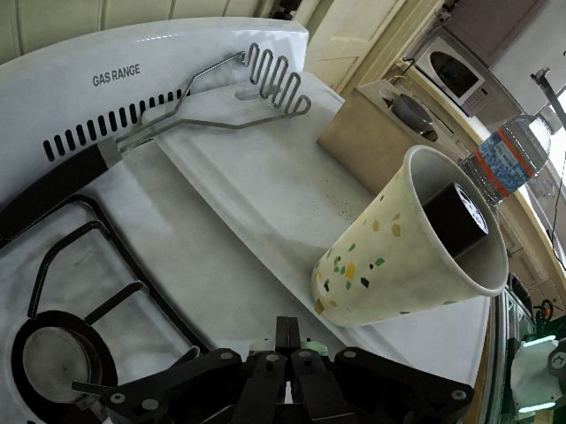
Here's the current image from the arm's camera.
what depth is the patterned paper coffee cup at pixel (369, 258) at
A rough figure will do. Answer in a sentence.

Looking through the camera, the patterned paper coffee cup at pixel (369, 258) is about 12cm away.

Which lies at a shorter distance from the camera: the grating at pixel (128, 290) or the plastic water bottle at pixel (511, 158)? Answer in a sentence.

When the grating at pixel (128, 290) and the plastic water bottle at pixel (511, 158) are compared by distance to the camera, the closer is the grating.

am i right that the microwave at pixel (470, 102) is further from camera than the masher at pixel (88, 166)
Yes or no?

yes

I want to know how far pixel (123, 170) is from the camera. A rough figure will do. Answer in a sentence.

The scene depth at pixel (123, 170) is 21cm.

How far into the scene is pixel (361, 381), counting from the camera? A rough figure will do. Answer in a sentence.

The camera is separated from pixel (361, 381) by 9cm.

